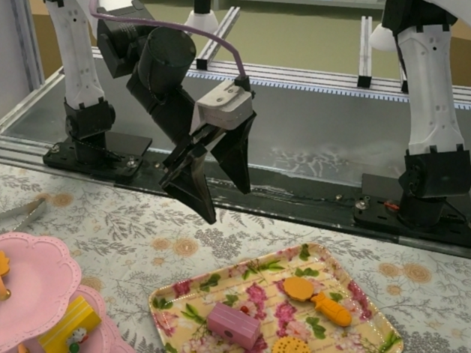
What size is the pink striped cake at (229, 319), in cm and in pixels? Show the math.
Physical size ≈ 7.0 cm
Edge pixels: (212, 310), (259, 334)
Size in the image = √((259 − 212)² + (334 − 310)²) = 53 px
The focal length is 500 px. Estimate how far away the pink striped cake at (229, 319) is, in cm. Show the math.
Distance = focal length × physical size ÷ size in the image = 500 × 7.0 ÷ 53 = 66.0 cm
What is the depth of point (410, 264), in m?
0.787
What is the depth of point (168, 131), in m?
0.628
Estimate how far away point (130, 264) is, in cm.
80.8
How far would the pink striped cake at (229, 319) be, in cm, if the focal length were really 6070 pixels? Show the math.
Distance = focal length × physical size ÷ size in the image = 6070 × 7.0 ÷ 53 = 801.7 cm
